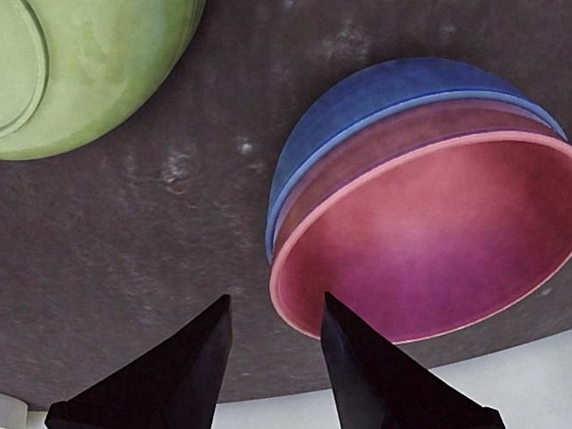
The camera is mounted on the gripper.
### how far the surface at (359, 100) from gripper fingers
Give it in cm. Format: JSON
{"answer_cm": 7.8}

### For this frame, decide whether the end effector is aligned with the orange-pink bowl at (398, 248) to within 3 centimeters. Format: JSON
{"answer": false}

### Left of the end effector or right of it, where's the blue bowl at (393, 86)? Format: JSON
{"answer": "right"}

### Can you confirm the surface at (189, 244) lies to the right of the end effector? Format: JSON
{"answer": false}

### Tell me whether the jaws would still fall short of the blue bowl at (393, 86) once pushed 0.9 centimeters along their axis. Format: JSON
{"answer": true}

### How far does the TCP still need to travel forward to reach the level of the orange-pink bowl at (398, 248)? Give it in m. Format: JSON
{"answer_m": 0.078}

